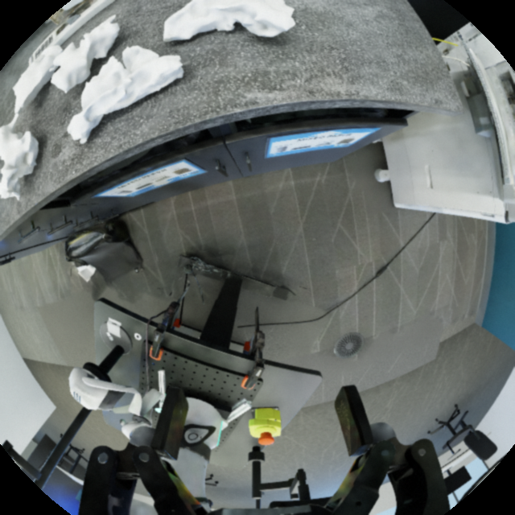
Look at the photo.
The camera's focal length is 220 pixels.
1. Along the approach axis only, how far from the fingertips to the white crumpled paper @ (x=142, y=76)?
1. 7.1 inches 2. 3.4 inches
1
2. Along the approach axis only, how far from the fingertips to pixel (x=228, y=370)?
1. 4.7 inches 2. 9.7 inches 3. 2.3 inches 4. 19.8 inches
2
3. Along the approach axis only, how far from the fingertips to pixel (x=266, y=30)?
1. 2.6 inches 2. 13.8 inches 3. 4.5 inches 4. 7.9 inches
4
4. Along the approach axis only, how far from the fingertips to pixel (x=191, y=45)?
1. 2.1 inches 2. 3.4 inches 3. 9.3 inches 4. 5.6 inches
3
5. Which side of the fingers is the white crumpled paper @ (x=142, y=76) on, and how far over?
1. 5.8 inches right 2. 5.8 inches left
2
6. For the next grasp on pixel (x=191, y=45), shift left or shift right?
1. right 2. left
2
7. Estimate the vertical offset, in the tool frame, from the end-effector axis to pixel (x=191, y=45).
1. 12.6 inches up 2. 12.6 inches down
1
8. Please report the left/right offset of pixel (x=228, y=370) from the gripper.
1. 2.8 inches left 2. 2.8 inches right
1
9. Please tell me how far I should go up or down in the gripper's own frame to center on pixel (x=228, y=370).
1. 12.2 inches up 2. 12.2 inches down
2
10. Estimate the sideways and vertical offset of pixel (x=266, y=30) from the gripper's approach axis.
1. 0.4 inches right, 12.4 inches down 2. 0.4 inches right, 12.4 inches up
2
